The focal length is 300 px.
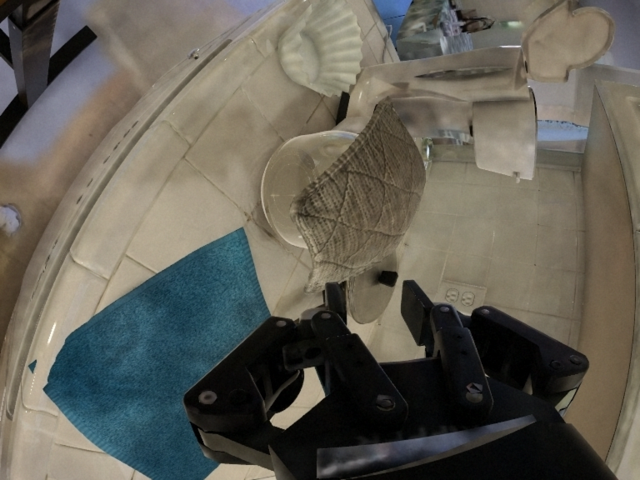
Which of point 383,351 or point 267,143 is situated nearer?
point 267,143

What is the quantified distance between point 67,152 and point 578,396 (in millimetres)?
1532

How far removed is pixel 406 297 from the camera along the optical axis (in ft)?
0.510

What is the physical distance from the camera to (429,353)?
122mm

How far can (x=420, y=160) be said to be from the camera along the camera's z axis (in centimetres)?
32.6

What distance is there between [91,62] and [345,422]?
1294 mm

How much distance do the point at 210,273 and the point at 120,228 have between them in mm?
115

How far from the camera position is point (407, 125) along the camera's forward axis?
533 millimetres

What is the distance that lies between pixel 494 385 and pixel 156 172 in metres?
0.294

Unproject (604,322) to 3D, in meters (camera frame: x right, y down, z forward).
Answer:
(0.467, 0.136, 0.309)

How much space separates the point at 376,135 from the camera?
0.273 metres

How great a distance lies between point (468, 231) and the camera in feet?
2.271

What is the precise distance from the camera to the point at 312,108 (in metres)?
0.409

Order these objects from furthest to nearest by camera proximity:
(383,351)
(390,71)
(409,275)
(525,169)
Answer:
(409,275) → (383,351) → (390,71) → (525,169)

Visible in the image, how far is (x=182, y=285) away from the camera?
0.931 ft

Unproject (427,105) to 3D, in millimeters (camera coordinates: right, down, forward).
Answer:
(194, -242, 468)

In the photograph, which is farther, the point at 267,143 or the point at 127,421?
the point at 267,143

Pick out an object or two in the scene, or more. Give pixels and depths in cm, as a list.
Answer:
- white coffee filter (331, 67): 40.0 cm
- beige quilted pot holder (387, 202): 28.4 cm
